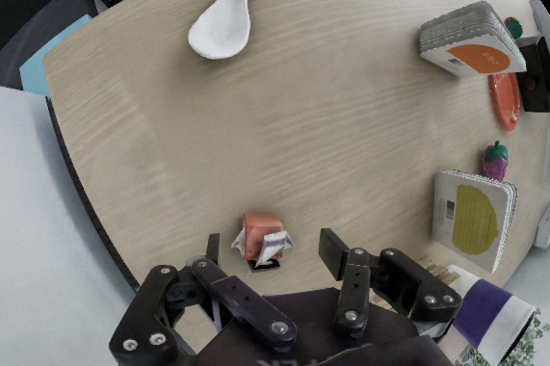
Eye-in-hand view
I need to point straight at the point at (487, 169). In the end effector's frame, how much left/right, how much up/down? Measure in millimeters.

314 mm to the right; 51 mm up.

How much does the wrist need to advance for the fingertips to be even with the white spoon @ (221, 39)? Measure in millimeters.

32 mm.

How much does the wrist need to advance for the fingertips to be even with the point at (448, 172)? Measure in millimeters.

22 mm.

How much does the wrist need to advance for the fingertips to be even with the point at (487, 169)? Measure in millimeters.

26 mm.

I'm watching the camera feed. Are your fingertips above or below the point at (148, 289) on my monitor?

Above.

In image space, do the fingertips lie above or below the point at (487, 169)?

Below.

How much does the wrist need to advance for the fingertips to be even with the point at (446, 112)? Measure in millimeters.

43 mm.

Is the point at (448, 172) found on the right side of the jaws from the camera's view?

Yes.

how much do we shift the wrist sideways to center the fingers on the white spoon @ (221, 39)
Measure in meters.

0.034 m to the left.

